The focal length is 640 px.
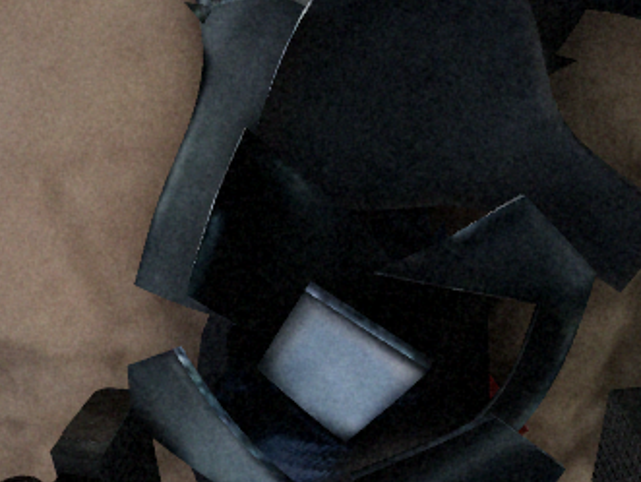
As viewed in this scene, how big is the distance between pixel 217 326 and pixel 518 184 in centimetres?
6.0

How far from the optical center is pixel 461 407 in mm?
118

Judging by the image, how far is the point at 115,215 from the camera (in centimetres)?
12.0

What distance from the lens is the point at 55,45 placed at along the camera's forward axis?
0.12 m

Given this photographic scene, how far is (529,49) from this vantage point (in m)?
0.09

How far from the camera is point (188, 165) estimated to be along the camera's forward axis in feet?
0.34

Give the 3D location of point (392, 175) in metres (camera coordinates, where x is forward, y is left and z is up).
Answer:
(0.101, -0.011, 0.010)

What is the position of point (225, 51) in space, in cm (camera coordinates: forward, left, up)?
(10.6, 1.7, 3.2)

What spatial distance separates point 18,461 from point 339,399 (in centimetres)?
8.5

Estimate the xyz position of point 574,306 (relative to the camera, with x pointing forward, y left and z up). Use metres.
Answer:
(0.094, -0.039, -0.011)

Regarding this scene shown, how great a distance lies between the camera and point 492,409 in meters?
0.09

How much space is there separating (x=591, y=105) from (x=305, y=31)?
68 mm

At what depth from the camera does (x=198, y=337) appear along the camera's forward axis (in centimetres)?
12.4

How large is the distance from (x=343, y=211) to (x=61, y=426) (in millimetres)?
80

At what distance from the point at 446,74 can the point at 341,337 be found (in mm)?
44

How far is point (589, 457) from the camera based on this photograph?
5.23 inches

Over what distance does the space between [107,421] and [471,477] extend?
53 millimetres

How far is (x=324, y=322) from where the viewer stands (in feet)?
0.25
